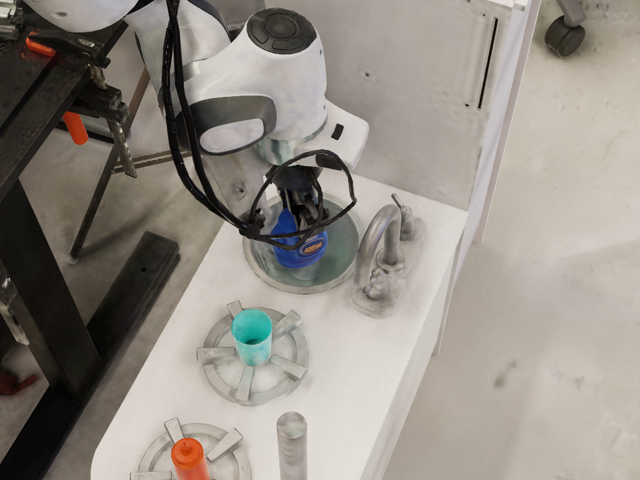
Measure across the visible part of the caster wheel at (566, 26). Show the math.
True size ≈ 7.3 cm
Endpoints: (552, 22), (585, 33)
Size in the image = √((585 − 552)² + (33 − 22)²) = 35 px
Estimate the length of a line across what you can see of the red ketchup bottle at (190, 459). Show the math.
True size ≈ 3.4 cm
Endpoints: (173, 465), (204, 456)
Size in the image = √((204 − 173)² + (465 − 456)²) = 32 px
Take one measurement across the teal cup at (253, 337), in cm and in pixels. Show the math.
True size ≈ 4.5 cm
Endpoints: (233, 337), (271, 337)
Size in the image = 271 − 233 = 38 px
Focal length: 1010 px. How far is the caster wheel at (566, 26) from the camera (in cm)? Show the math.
Distance = focal length × true size / size in the image = 1010 × 7.3 / 35 = 210.7 cm
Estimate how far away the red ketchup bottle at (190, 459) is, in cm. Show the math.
Distance = focal length × true size / size in the image = 1010 × 3.4 / 32 = 107.3 cm
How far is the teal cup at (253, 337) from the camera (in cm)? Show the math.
Distance = focal length × true size / size in the image = 1010 × 4.5 / 38 = 119.6 cm
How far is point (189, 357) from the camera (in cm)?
126.3
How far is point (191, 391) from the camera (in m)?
1.238
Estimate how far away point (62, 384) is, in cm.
163.2
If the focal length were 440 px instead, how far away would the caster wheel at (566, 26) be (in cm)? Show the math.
Distance = focal length × true size / size in the image = 440 × 7.3 / 35 = 91.8 cm
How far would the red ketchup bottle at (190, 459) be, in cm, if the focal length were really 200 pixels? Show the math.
Distance = focal length × true size / size in the image = 200 × 3.4 / 32 = 21.2 cm
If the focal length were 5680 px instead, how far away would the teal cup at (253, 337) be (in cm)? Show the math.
Distance = focal length × true size / size in the image = 5680 × 4.5 / 38 = 672.6 cm
